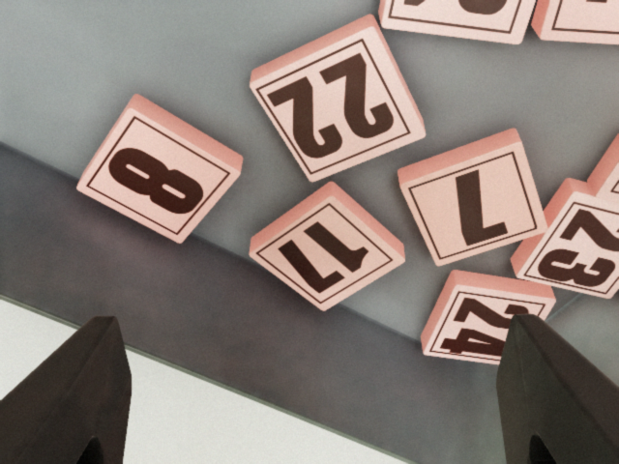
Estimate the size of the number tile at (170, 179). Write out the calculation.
Real span ≈ 3.0 cm
Edges: (104, 139), (213, 205)
Apparent span = sqrt((213 - 104)^2 + (205 - 139)^2) = 127 px
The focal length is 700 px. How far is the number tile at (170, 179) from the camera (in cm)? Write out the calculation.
Depth = focal length * real span / apparent span = 700 * 3.0 / 127 = 16.5 cm
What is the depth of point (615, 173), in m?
0.166
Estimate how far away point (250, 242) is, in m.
0.191
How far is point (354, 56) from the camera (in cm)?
14.7
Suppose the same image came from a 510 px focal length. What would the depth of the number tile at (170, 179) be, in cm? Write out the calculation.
Depth = focal length * real span / apparent span = 510 * 3.0 / 127 = 12.0 cm
